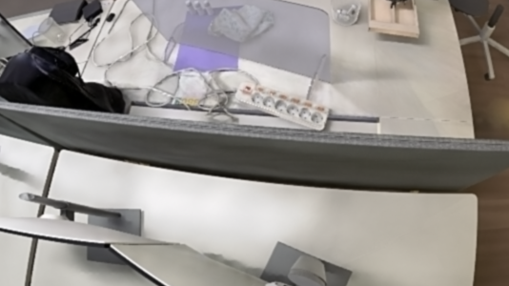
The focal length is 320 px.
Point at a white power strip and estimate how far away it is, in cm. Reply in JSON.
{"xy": [282, 108], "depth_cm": 102.9}
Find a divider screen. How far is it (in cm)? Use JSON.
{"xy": [274, 36], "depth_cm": 92.5}
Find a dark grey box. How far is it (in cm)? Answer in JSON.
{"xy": [63, 12], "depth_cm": 152.4}
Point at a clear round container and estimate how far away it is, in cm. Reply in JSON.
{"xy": [343, 4], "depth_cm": 117.2}
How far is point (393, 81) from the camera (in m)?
1.01
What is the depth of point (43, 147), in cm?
121.7
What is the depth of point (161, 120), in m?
0.66
